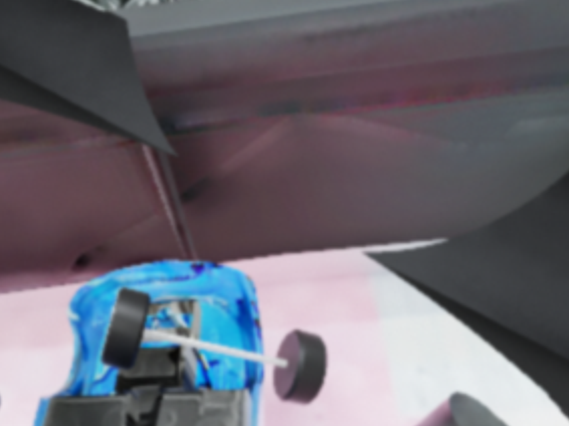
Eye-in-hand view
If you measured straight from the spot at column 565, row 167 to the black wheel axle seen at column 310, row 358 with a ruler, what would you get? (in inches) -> around 4 inches
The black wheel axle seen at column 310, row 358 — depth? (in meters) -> around 0.12 meters
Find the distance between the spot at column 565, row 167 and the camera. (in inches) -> around 6 inches
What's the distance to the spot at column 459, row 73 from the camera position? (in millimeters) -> around 122 millimeters
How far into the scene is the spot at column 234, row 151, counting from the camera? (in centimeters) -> around 13 centimeters
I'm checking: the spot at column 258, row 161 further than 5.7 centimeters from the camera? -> yes
